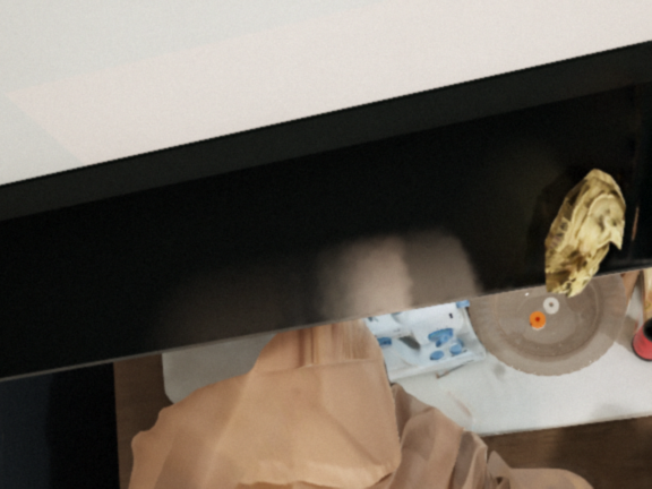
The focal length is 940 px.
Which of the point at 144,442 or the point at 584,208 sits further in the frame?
the point at 144,442

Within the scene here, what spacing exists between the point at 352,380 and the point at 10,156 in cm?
50.9

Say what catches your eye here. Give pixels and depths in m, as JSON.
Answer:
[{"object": "yellow fabric", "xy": [573, 252], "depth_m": 1.082}, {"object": "red thread cone", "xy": [646, 335], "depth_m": 1.198}]

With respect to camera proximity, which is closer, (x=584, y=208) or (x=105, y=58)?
(x=105, y=58)

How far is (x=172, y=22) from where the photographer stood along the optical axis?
0.920 metres

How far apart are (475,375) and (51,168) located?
651 mm

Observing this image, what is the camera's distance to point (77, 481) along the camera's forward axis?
1714 millimetres

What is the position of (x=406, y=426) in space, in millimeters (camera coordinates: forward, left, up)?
(1241, -106, -238)

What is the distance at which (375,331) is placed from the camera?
122.7cm

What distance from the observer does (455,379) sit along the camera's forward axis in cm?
135.8

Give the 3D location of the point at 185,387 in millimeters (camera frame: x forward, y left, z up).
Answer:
(1439, 216, -220)

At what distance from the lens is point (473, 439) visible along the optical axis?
1.281 m

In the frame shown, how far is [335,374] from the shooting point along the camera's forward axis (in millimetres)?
1212

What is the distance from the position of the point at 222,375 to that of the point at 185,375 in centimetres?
6.0

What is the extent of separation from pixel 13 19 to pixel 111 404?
118.8cm

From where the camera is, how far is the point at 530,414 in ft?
4.340

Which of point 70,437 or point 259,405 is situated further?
point 70,437

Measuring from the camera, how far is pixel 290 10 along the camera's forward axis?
929 mm
